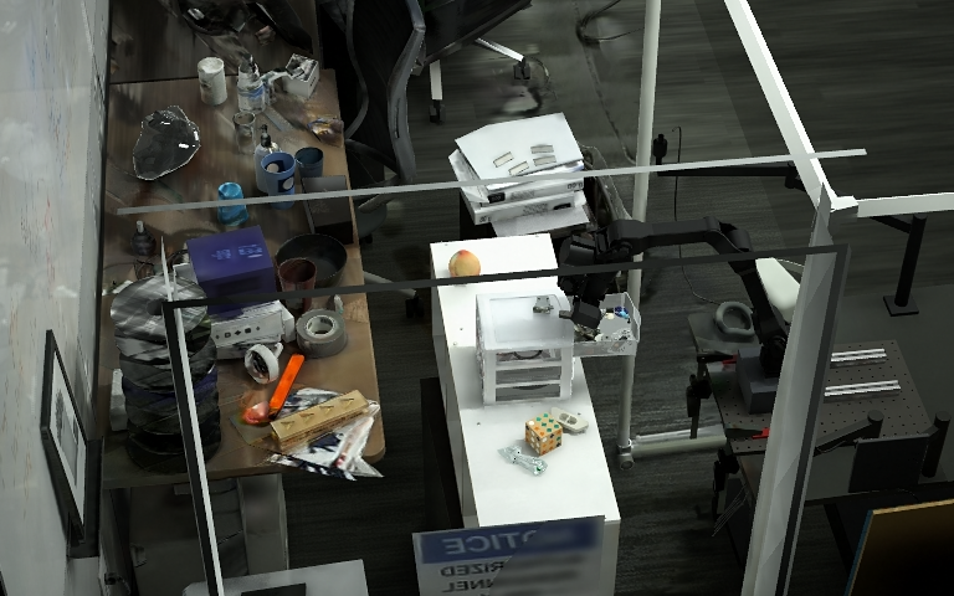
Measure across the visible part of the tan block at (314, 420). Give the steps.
Actual size: about 22.5 cm
Opposite edges: (272, 438), (366, 400)
Apparent size = sqrt((366 - 272)^2 + (438 - 400)^2) = 101 px
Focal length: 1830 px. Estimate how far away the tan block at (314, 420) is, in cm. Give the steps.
Distance from the camera = focal length * actual size / apparent size = 1830 * 22.5 / 101 = 407.7 cm
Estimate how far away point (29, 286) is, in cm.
340.5
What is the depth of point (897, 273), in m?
5.608
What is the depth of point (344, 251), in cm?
443.6
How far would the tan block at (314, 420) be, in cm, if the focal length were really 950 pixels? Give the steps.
Distance from the camera = focal length * actual size / apparent size = 950 * 22.5 / 101 = 211.6 cm
